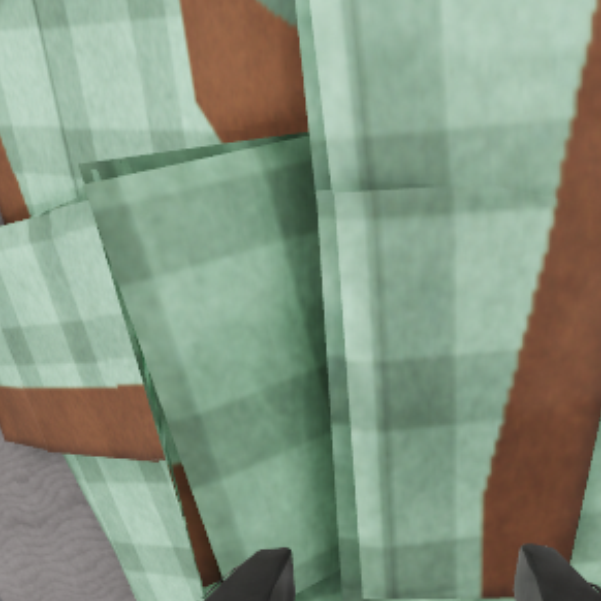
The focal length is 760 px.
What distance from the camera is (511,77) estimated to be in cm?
12.8

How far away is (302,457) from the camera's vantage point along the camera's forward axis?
15.8 cm

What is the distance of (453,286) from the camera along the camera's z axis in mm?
135

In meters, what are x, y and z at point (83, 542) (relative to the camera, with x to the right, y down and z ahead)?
(-0.096, 0.109, 0.341)

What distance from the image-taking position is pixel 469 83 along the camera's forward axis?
5.08 inches

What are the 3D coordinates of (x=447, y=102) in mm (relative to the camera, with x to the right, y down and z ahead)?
(25, -32, 130)

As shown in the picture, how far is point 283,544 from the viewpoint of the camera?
6.16 inches

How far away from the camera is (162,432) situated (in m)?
0.150

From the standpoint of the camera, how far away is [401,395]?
0.140m

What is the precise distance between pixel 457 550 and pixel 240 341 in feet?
0.202

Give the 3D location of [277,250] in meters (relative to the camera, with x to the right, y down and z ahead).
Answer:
(-0.004, -0.009, 0.154)

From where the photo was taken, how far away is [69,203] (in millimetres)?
257

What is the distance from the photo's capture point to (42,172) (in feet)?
0.876

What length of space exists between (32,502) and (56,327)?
129mm
